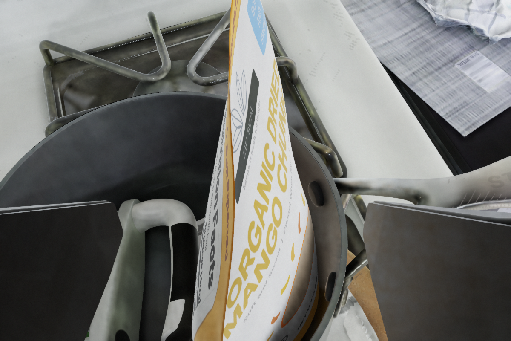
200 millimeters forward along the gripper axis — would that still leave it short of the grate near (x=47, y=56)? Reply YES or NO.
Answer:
YES
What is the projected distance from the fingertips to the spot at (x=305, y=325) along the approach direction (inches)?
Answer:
2.1 inches
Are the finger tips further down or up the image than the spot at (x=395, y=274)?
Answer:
up
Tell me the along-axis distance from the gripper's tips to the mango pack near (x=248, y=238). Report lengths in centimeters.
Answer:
0.6 centimeters
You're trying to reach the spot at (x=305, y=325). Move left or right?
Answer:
right
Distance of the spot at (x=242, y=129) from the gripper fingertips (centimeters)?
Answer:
2.7 centimeters
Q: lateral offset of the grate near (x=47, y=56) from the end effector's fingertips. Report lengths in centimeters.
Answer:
19.7 centimeters to the left
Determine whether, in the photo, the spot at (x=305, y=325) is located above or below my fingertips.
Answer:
below
